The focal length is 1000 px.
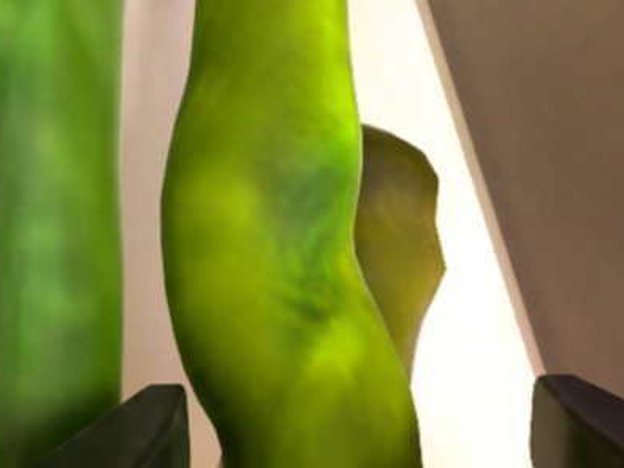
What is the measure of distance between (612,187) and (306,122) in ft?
0.185

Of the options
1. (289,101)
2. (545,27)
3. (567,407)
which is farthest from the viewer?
(545,27)

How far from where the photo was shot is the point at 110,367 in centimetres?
12.0

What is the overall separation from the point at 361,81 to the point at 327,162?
0.053 metres

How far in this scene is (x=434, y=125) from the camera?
175 mm

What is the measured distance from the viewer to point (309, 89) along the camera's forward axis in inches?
4.82

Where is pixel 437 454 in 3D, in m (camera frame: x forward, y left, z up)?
(0.160, -0.020, -0.036)

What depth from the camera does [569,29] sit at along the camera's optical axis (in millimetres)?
154

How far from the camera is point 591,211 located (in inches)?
6.17

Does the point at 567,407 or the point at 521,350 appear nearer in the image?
the point at 567,407

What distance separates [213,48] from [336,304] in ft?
0.122

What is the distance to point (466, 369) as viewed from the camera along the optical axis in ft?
0.543

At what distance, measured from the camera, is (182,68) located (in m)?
0.158

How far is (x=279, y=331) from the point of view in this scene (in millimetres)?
112

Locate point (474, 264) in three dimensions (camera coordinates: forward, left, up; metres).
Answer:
(0.171, -0.028, -0.005)

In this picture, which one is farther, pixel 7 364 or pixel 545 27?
pixel 545 27

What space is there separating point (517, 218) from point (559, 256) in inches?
0.43

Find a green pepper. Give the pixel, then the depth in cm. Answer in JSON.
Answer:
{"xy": [317, 348], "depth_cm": 11.2}
